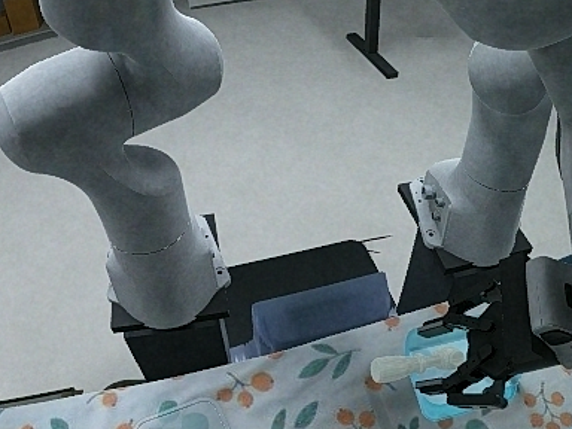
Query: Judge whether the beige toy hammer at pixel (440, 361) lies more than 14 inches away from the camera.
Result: Yep.
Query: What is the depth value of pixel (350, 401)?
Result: 22.3 inches.
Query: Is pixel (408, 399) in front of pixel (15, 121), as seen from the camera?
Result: Nope.
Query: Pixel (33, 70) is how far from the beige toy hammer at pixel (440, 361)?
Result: 21.9 inches.
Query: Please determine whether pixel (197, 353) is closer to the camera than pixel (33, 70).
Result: Nope.
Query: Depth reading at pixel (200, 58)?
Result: 17.7 inches.
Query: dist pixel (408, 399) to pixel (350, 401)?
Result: 2.9 inches.
